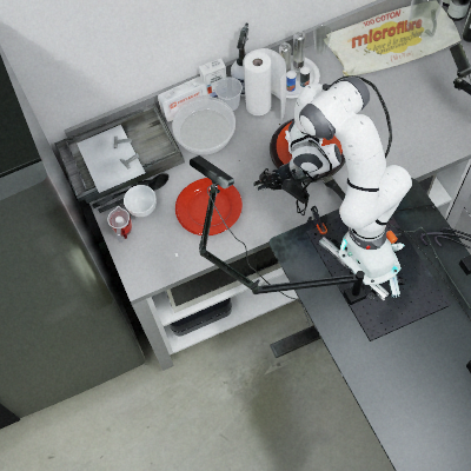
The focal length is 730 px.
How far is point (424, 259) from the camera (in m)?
2.54
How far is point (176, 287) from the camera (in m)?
2.95
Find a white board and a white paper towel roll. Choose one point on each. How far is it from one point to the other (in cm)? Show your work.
White board: pixel (101, 148), depth ~ 303.4 cm
White paper towel roll: pixel (273, 72), depth ~ 299.2 cm
Offset across the image ~ 77.6 cm
Depth offset = 303.4 - 299.2 = 4.2 cm
Straight-line distance = sqrt(offset across the image**2 + depth offset**2) = sqrt(77.6**2 + 4.2**2) = 77.7 cm
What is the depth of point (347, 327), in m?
2.47
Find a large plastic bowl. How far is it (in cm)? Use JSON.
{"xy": [194, 125], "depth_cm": 308.0}
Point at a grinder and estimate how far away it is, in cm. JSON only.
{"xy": [302, 37], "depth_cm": 296.0}
